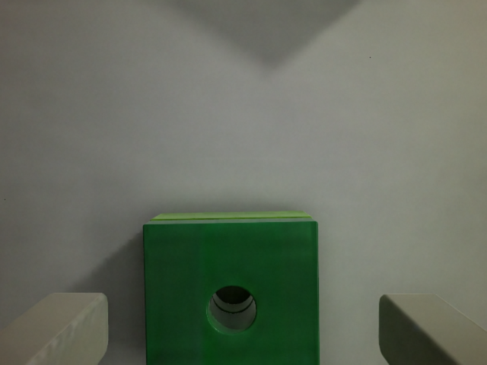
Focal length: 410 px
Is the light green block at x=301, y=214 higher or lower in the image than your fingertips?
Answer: Higher.
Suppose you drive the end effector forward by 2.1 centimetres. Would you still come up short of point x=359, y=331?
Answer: Yes.
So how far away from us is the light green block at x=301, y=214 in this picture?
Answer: 15.5 centimetres.
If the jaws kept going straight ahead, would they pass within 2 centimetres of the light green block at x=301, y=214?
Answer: No.
